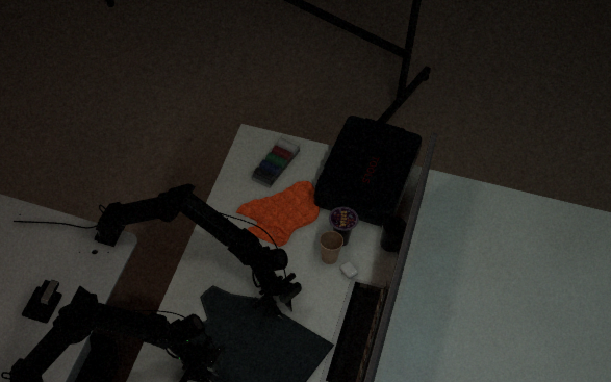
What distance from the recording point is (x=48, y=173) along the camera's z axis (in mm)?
4248

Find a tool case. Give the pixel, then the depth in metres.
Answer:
(359, 176), 3.217 metres

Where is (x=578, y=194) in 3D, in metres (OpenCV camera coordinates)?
(1.199, 0.014, 4.324)

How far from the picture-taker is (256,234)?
3149 millimetres

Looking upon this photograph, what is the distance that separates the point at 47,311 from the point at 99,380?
23.55 inches

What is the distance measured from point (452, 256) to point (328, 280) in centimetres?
41.3

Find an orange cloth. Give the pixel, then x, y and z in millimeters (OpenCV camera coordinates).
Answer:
(277, 211), at (-92, 68, 3209)

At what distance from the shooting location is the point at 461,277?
3.095 metres

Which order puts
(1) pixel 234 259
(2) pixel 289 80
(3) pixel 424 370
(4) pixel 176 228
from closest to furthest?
(3) pixel 424 370
(1) pixel 234 259
(4) pixel 176 228
(2) pixel 289 80

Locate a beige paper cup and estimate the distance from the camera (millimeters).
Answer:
[327, 245], 3110 millimeters

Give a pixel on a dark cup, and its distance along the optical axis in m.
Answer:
[338,218], 3.076 m

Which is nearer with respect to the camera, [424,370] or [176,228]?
[424,370]

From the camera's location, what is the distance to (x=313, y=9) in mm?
4471

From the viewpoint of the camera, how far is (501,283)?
3.088 metres

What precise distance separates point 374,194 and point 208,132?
57.49 inches

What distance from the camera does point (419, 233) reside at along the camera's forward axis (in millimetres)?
3197

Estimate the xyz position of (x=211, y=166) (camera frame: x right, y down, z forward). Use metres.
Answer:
(-0.413, -0.110, 4.321)

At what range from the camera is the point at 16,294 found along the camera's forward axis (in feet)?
9.709

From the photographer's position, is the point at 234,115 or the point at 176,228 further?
the point at 234,115

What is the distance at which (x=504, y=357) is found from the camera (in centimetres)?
291.9

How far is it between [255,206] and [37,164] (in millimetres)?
1467
